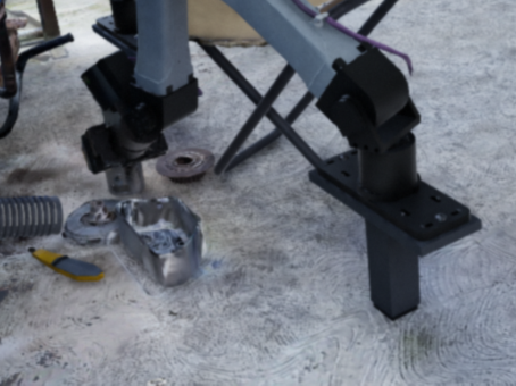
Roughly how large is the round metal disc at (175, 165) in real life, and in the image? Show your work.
Physical size ≈ 9.0 cm
Opposite edges: (155, 165), (211, 165)
Apparent size = 211 - 155 = 56 px
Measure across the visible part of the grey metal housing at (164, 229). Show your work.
Physical size ≈ 9.7 cm
Opposite edges: (135, 257), (188, 208)
Apparent size = sqrt((188 - 135)^2 + (257 - 208)^2) = 72 px
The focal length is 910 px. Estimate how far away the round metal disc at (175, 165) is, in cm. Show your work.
Distance = focal length * physical size / apparent size = 910 * 9.0 / 56 = 146.2 cm
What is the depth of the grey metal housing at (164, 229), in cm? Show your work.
Distance = focal length * physical size / apparent size = 910 * 9.7 / 72 = 122.6 cm
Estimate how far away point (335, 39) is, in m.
0.953
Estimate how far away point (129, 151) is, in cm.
125.6
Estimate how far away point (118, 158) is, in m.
1.296
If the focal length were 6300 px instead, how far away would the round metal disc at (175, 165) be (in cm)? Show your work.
Distance = focal length * physical size / apparent size = 6300 * 9.0 / 56 = 1012.5 cm
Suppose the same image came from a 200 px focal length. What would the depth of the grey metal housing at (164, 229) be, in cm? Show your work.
Distance = focal length * physical size / apparent size = 200 * 9.7 / 72 = 26.9 cm
